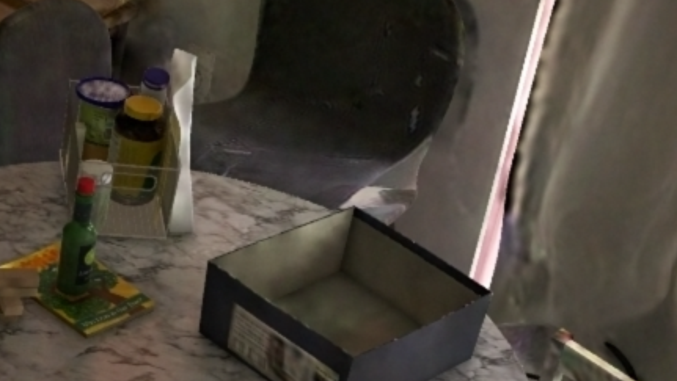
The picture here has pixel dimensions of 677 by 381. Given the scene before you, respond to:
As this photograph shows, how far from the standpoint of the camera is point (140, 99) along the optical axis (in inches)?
127.59

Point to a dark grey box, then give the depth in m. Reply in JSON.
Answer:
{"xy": [343, 281], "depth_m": 3.213}

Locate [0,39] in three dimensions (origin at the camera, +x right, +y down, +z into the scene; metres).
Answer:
(-0.560, -0.250, 3.593)

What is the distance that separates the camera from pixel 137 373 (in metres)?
2.92

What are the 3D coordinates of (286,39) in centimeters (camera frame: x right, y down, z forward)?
(-10.2, -29.7, 427.4)

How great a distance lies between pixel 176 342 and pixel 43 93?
908mm

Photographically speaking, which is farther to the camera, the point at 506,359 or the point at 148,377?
the point at 506,359

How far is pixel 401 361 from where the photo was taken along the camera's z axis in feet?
9.64

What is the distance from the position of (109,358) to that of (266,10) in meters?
1.47

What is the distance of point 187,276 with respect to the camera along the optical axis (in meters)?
3.15

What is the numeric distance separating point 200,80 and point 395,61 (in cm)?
57.9

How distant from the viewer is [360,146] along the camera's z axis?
165.24 inches

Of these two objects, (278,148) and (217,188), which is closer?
(217,188)

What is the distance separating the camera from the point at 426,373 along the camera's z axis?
3018 mm

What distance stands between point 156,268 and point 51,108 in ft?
2.45

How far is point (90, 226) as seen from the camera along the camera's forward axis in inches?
117.59

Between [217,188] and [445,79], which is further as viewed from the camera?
[445,79]

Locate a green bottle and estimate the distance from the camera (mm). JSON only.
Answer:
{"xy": [77, 254], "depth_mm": 2987}

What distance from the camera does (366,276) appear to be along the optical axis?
3204 millimetres
